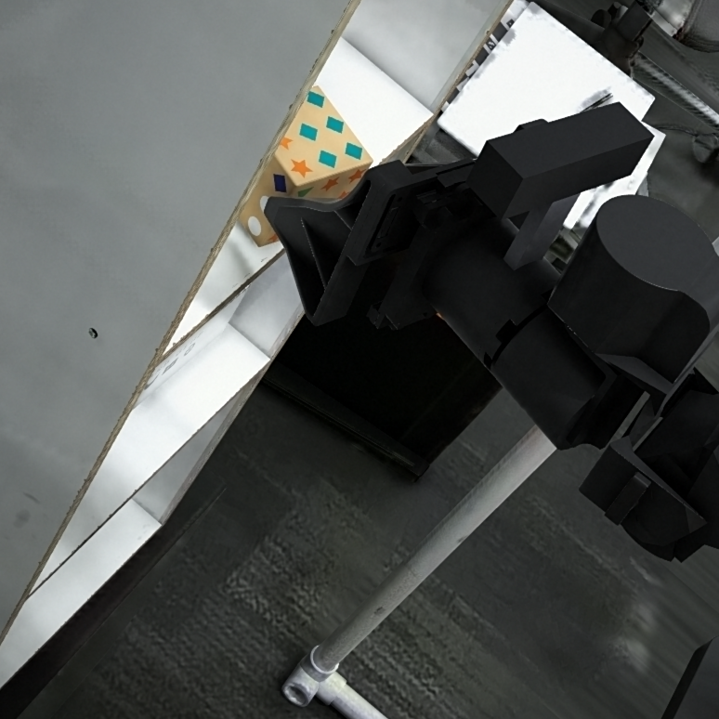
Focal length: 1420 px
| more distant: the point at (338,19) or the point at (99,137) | The point at (99,137). |
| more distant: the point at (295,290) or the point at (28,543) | The point at (295,290). |
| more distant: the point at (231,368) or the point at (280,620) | The point at (280,620). |
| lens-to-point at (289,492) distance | 204.8 cm. |
